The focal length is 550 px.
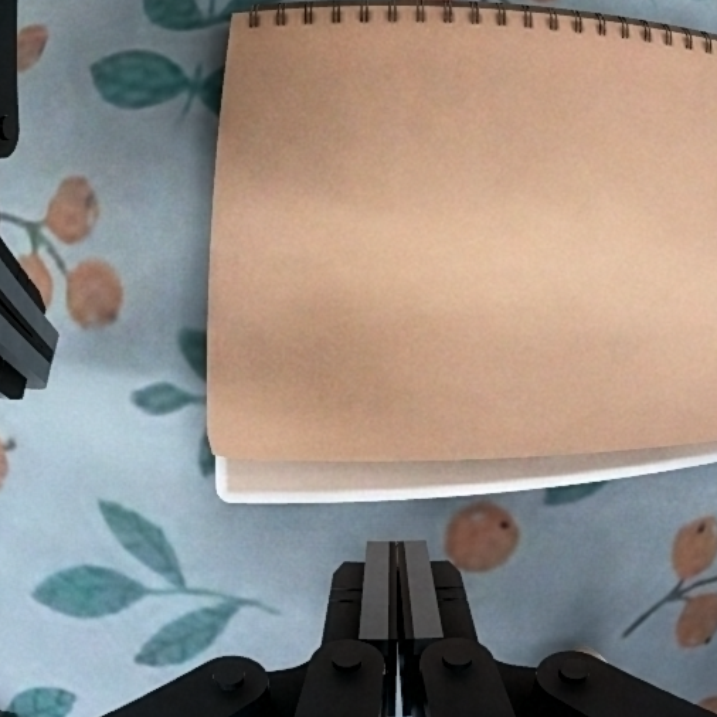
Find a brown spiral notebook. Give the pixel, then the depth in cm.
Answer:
[479, 320], 14.3 cm

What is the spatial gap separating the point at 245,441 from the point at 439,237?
7.5 cm

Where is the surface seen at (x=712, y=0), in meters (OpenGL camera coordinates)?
(0.137, 0.136, -0.150)

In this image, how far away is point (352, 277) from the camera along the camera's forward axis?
14.4 cm

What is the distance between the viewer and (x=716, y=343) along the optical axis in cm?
14.2

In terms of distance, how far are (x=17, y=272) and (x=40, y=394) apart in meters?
0.067

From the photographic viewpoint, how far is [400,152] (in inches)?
5.65

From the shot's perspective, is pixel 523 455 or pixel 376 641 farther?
pixel 523 455

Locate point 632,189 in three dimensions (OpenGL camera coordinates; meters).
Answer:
(0.080, 0.049, -0.142)

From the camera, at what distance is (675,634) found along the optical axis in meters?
0.156

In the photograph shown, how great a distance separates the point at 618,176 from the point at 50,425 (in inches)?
7.54

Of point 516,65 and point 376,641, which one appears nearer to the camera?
point 376,641

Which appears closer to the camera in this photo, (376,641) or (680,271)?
(376,641)

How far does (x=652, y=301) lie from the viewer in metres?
0.142

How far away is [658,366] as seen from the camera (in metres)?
0.142

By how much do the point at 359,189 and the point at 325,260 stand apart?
0.022 metres

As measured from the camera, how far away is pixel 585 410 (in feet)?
0.468

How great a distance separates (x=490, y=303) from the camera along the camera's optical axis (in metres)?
0.143
